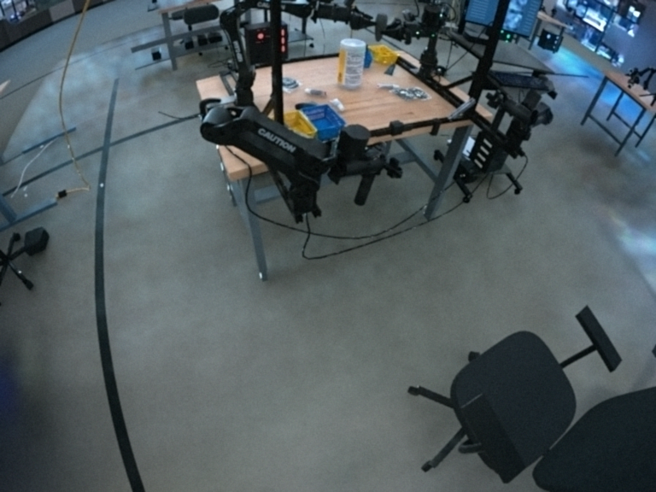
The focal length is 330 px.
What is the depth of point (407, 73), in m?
1.522
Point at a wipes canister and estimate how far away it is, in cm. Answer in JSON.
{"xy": [354, 57], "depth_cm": 122.1}
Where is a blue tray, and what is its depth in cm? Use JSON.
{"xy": [322, 123], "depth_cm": 116.6}
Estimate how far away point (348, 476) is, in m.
1.172
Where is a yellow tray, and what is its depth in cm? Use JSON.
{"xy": [382, 52], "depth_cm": 163.1}
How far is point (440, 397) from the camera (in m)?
1.290
